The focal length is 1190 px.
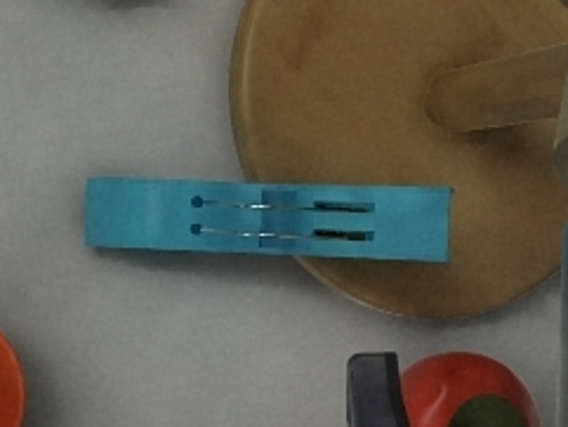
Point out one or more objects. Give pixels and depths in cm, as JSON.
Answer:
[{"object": "blue clothes peg", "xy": [253, 218], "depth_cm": 38.4}]

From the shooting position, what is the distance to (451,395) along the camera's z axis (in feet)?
1.332

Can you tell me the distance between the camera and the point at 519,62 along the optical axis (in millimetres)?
381

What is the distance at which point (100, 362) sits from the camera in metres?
0.405

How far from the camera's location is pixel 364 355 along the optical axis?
0.165 meters

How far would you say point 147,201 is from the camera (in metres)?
0.382

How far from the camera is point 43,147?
15.72 inches

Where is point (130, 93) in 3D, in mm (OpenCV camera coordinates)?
(-52, -40, 410)

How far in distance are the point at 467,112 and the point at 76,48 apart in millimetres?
133

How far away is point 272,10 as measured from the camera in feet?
1.355

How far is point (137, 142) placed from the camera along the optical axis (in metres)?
0.411

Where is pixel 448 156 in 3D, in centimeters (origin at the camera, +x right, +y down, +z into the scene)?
(6.1, -2.1, 43.7)
